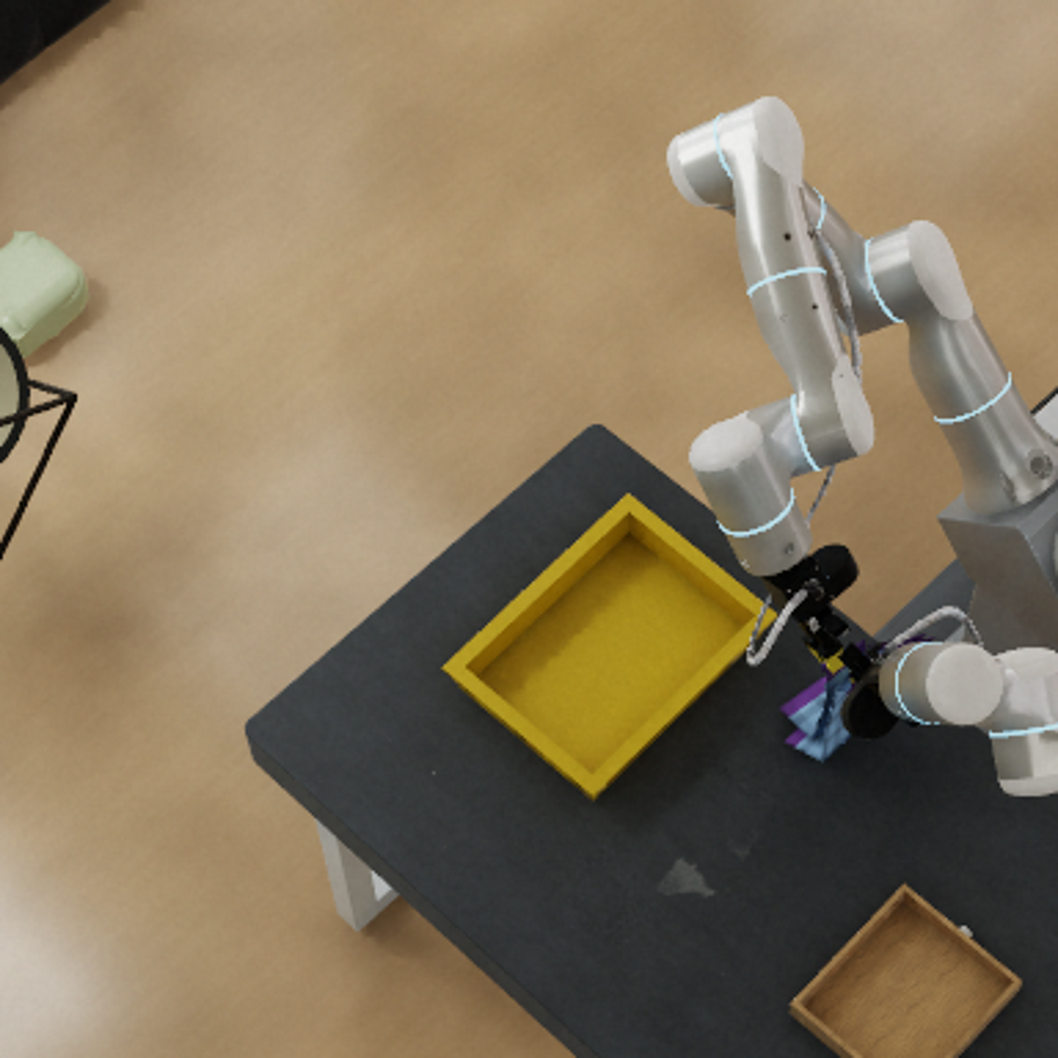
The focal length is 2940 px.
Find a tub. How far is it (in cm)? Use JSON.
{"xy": [615, 695], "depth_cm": 414.2}
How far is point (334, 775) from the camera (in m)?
4.08
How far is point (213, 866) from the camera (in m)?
4.84
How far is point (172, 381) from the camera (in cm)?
521.3
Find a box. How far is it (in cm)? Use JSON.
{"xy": [954, 990], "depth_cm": 397.9}
